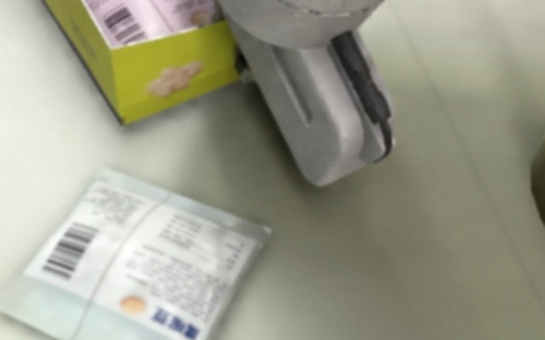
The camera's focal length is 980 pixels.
Query: Tell me the distance between the camera and the yellow cardboard display box seen at <205, 52>. Give it in meters. Number only.
Result: 0.559
Query: Say the depth of point <211, 161>. Give it in meters. Number only.
Result: 0.577
Query: Is the camera more than 1.2 m away from the white packet seen at <104, 258>? Reply YES or NO.
Result: NO.
Query: The yellow cardboard display box seen at <205, 52> from the white packet seen at <104, 258>, distance, in meters? Number only.
Result: 0.133
Query: I'm wondering how far point <504, 183> is from point <172, 263>. Give it in meters. Number only.
Result: 0.203
Query: Of the two, point <355, 227> and point <429, 13>, which is closest to the camera?
Result: point <355, 227>
Query: How far does point <259, 334> lie from the point of view of this shot, in meters? Number only.
Result: 0.507
Query: How far back from the lens is point <504, 183>, in meters? Number only.
Result: 0.573
